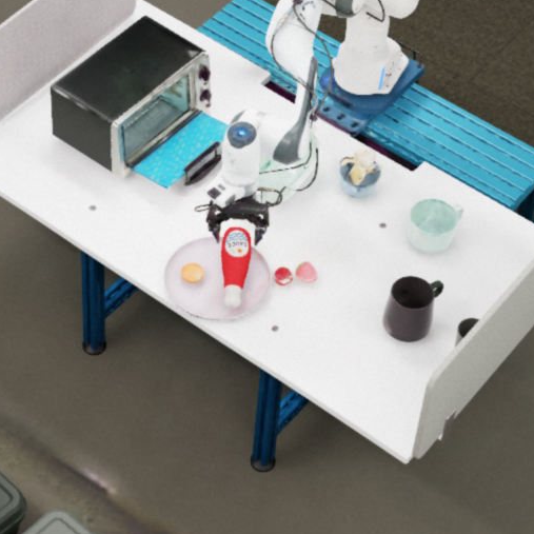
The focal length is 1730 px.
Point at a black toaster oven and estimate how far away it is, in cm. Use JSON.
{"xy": [121, 118], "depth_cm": 441.6}
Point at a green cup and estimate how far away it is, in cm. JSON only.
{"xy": [436, 215], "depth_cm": 447.5}
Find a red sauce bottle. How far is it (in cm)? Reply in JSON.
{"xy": [236, 270], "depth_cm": 426.7}
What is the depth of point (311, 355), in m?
4.178
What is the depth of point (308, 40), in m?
4.057
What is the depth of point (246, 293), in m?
4.294
